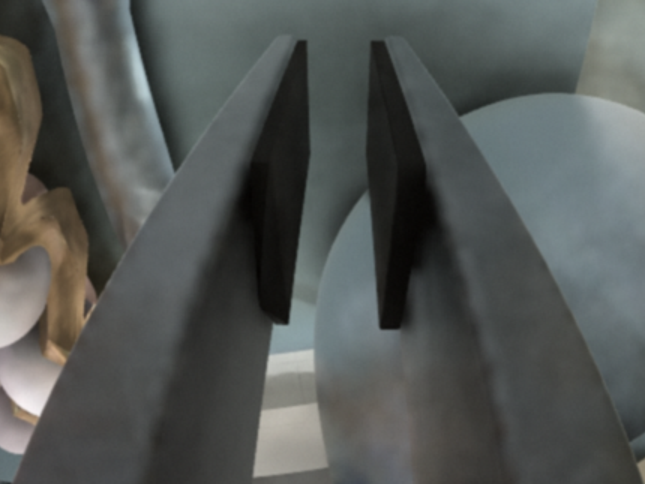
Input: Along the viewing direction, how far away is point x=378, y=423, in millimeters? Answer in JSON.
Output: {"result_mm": 88}
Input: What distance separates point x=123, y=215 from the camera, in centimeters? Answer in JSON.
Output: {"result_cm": 12.7}
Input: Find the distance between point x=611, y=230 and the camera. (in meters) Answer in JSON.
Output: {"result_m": 0.068}
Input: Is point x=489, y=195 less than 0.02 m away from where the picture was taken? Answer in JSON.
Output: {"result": false}
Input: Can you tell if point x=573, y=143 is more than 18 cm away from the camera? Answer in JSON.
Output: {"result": false}
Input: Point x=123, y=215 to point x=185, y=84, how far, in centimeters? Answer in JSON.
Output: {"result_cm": 4.7}
